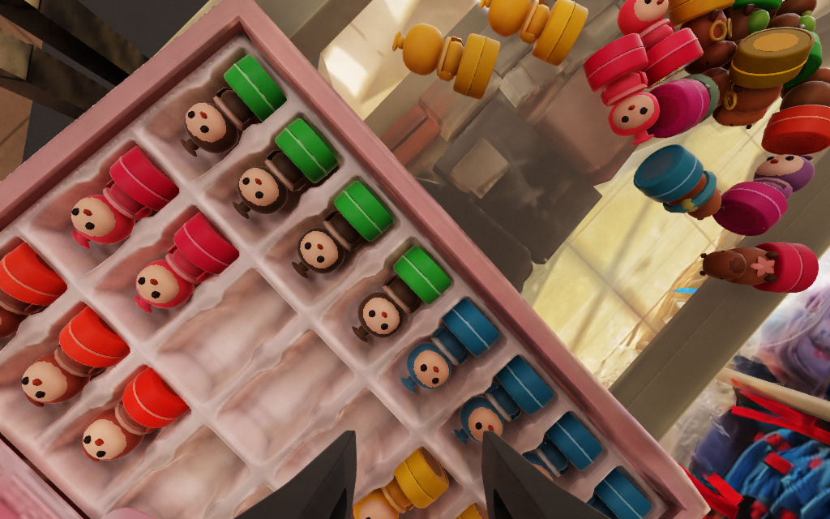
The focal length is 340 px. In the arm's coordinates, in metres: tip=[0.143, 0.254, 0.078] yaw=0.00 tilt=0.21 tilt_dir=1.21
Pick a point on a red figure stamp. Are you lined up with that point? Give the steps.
Red figure stamp: pixel (638, 112)
Spot straight below the gripper: (409, 388)
Error right in the picture ≈ 0.094 m
Error up in the picture ≈ 0.116 m
Picture right, in the arm's axes = (cos(yaw), sin(yaw)) = (cos(0.00), sin(0.00)) = (1.000, 0.000)
Picture up, in the arm's axes = (-sin(yaw), cos(yaw)) = (0.000, 1.000)
Move = error right · picture right + error up · picture up = 0.094 · (1.000, 0.000) + 0.116 · (0.000, 1.000) = (0.094, 0.116) m
Goal = tip + move = (0.143, 0.254) + (0.094, 0.116) = (0.237, 0.370) m
Length of the move = √(0.094² + 0.116²) = 0.149 m
Lined up (within 0.02 m)? 0.149 ≥ 0.02, so no
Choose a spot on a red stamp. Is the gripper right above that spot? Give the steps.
Red stamp: pixel (117, 429)
Spot straight below the gripper: (409, 388)
Error right in the picture ≈ -0.109 m
Error up in the picture ≈ -0.007 m
Picture right, in the arm's axes = (cos(yaw), sin(yaw)) = (cos(0.00), sin(0.00)) = (1.000, 0.000)
Picture up, in the arm's axes = (-sin(yaw), cos(yaw)) = (0.000, 1.000)
Move = error right · picture right + error up · picture up = -0.109 · (1.000, 0.000) + (-0.007) · (0.000, 1.000) = (-0.109, -0.007) m
Goal = tip + move = (0.143, 0.254) + (-0.109, -0.007) = (0.034, 0.247) m
Length of the move = √((-0.109)² + (-0.007)²) = 0.109 m
Lined up (within 0.02 m)? 0.109 ≥ 0.02, so no
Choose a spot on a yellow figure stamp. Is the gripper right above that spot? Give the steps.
Yellow figure stamp: pixel (447, 59)
Spot straight below the gripper: (409, 388)
Error right in the picture ≈ 0.015 m
Error up in the picture ≈ 0.136 m
Picture right, in the arm's axes = (cos(yaw), sin(yaw)) = (cos(0.00), sin(0.00)) = (1.000, 0.000)
Picture up, in the arm's axes = (-sin(yaw), cos(yaw)) = (0.000, 1.000)
Move = error right · picture right + error up · picture up = 0.015 · (1.000, 0.000) + 0.136 · (0.000, 1.000) = (0.015, 0.136) m
Goal = tip + move = (0.143, 0.254) + (0.015, 0.136) = (0.158, 0.390) m
Length of the move = √(0.015² + 0.136²) = 0.137 m
Lined up (within 0.02 m)? 0.137 ≥ 0.02, so no
